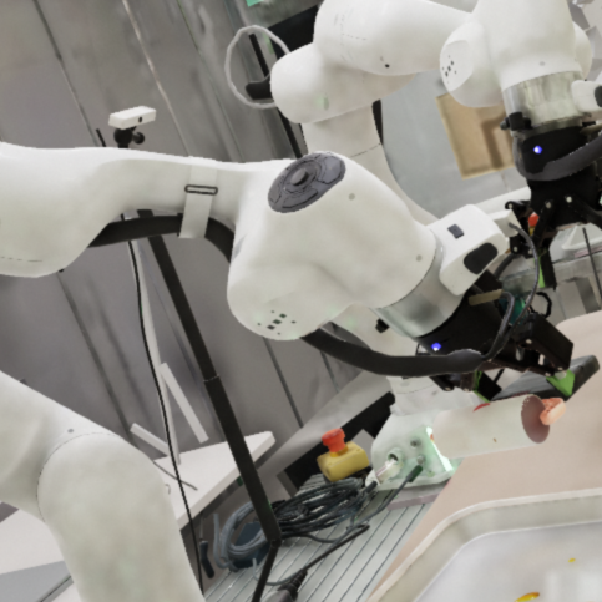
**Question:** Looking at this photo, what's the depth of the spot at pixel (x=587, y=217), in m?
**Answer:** 1.21 m.

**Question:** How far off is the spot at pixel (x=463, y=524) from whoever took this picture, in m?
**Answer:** 1.21 m.

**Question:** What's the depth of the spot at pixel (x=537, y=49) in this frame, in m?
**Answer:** 1.21 m.

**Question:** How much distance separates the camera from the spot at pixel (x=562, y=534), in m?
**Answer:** 1.14 m.

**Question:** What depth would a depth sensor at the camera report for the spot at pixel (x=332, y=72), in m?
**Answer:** 1.62 m.

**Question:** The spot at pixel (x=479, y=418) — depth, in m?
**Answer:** 1.06 m.

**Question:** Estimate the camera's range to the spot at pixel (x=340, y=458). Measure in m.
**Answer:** 1.98 m.

